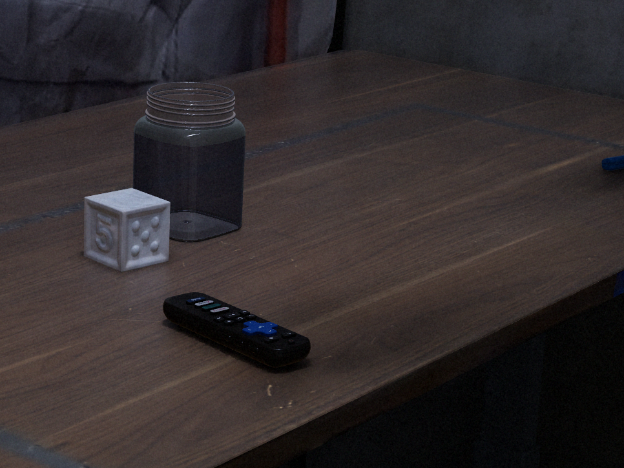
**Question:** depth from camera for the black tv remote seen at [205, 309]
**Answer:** Around 1.40 meters.

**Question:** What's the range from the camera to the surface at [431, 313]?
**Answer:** Around 1.48 meters.

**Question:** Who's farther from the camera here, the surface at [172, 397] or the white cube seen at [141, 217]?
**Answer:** The white cube seen at [141, 217].

